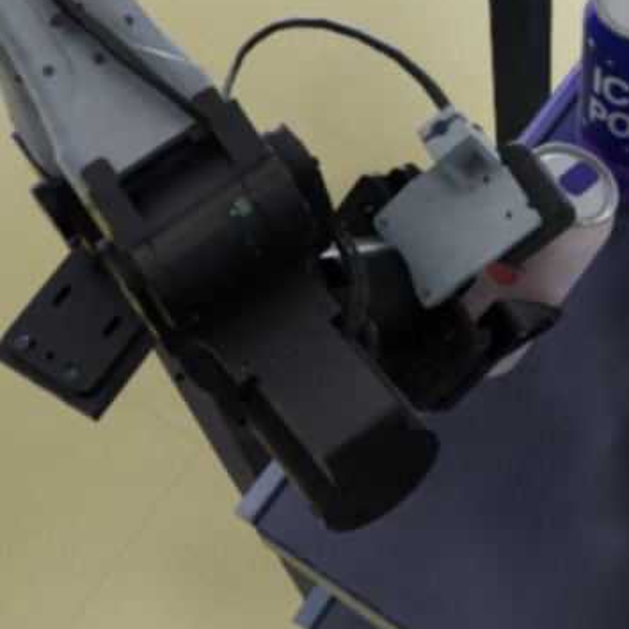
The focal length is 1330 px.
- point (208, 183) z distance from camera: 19.3 inches
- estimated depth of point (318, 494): 20.3 inches
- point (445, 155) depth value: 22.2 inches
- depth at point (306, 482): 20.5 inches
